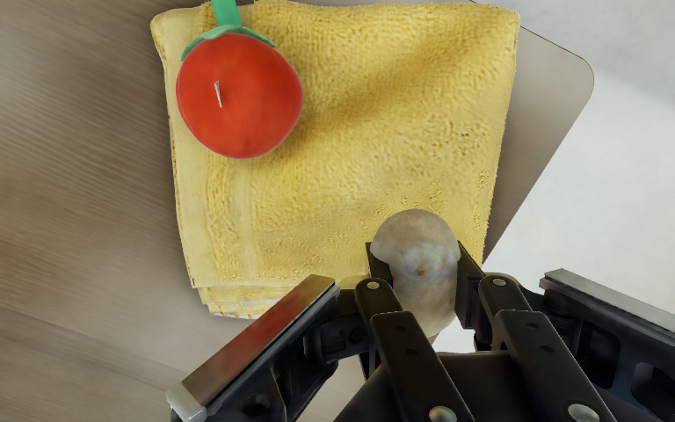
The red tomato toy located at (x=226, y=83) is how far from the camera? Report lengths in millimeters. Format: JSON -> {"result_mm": 138}
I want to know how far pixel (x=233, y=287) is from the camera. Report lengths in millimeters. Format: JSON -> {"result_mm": 223}
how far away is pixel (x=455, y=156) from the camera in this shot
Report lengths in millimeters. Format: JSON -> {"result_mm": 182}
